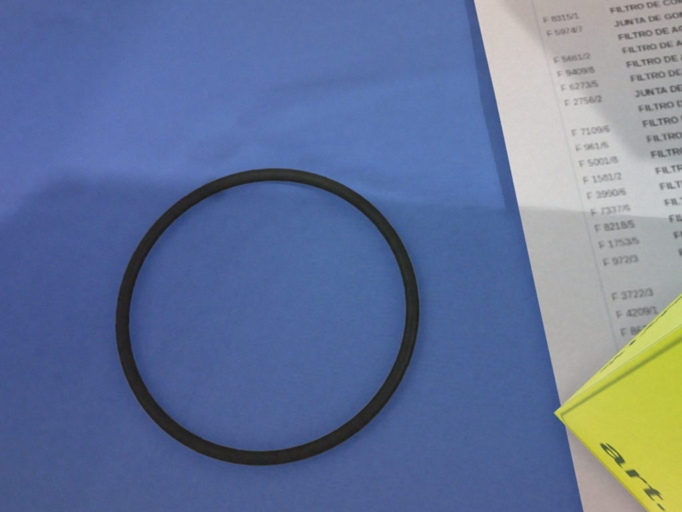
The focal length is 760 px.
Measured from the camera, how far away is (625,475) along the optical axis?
0.17 meters

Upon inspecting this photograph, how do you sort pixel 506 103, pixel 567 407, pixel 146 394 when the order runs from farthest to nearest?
pixel 506 103, pixel 146 394, pixel 567 407

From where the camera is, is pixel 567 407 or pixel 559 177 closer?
pixel 567 407

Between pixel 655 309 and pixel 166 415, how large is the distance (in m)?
0.12

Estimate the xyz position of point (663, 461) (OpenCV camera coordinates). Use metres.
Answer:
(0.059, 0.038, 0.139)

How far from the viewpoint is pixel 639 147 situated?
20.2cm

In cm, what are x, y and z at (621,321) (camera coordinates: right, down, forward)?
(6.9, 1.6, 18.7)

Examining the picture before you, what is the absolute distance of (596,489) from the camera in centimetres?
17.4

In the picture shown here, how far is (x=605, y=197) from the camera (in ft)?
0.65

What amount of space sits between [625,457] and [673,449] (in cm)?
2.7

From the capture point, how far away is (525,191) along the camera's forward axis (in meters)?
0.20

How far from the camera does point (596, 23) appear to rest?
8.46 inches

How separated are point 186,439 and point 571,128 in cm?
12.9

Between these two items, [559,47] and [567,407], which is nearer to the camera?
[567,407]

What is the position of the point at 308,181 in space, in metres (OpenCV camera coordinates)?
(-0.009, -0.020, 0.204)

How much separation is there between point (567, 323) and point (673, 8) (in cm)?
9.9

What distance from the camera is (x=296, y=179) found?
204 millimetres

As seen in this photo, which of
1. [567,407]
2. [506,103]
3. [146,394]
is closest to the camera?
[567,407]

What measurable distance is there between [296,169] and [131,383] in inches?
2.76

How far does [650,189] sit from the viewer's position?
0.648 feet

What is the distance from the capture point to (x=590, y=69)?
210 mm

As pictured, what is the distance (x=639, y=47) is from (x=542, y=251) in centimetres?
6.8
